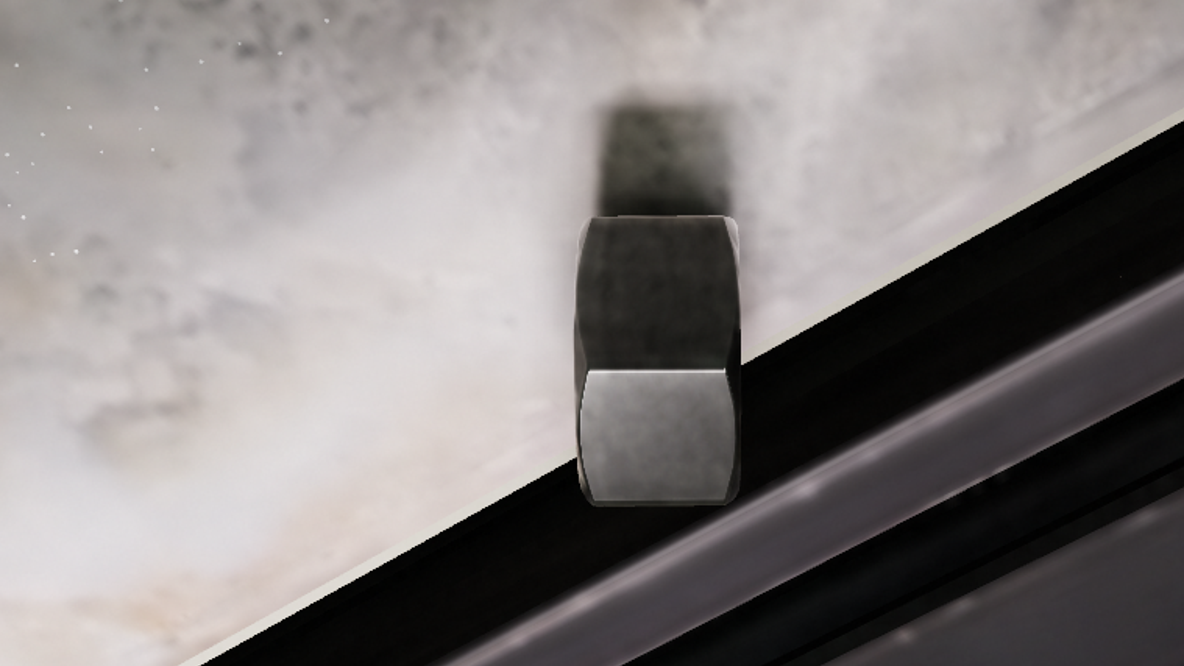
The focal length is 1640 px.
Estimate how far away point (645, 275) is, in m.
0.113
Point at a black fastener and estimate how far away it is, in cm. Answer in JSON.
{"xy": [627, 334], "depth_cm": 11.1}
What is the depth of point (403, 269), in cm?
13.0
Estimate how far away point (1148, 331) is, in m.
0.131
